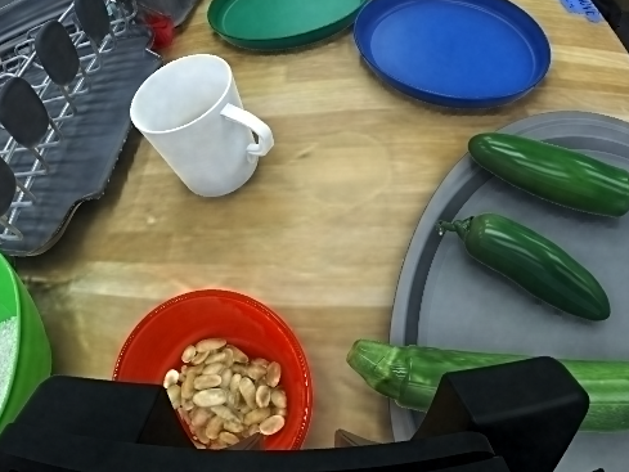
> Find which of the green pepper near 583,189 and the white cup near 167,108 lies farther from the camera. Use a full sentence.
Given the green pepper near 583,189 and the white cup near 167,108, the farther one from the lens is the white cup.
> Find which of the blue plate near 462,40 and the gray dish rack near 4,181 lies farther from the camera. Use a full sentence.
Given the blue plate near 462,40 and the gray dish rack near 4,181, the farther one from the lens is the blue plate.
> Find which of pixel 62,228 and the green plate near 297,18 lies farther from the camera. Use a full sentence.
Given pixel 62,228 and the green plate near 297,18, the farther one from the lens is the green plate near 297,18.
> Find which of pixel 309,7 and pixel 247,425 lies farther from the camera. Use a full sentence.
Given pixel 309,7 and pixel 247,425, the farther one from the lens is pixel 309,7.
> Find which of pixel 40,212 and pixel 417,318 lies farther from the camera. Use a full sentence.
Given pixel 40,212 and pixel 417,318, the farther one from the lens is pixel 40,212.
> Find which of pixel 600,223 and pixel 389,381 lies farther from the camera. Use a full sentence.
Given pixel 600,223 and pixel 389,381, the farther one from the lens is pixel 600,223.
